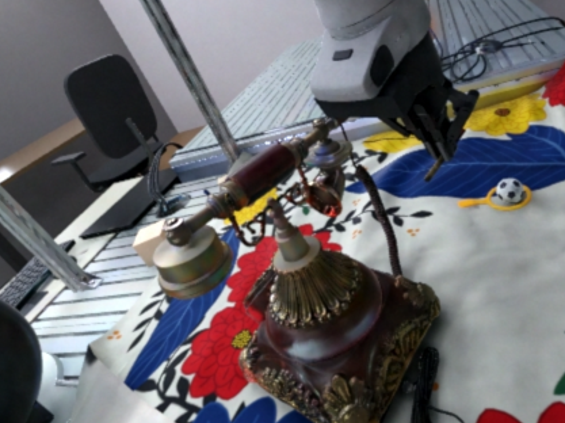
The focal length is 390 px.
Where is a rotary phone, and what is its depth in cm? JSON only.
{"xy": [317, 330], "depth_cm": 37.7}
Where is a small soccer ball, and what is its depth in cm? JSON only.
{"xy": [515, 191], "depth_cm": 54.8}
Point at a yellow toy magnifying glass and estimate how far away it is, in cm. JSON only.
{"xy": [470, 201], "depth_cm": 59.5}
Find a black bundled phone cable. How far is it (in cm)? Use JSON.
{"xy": [428, 369], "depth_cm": 39.0}
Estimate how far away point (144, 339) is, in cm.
59.8
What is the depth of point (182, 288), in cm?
28.7
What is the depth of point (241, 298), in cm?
59.7
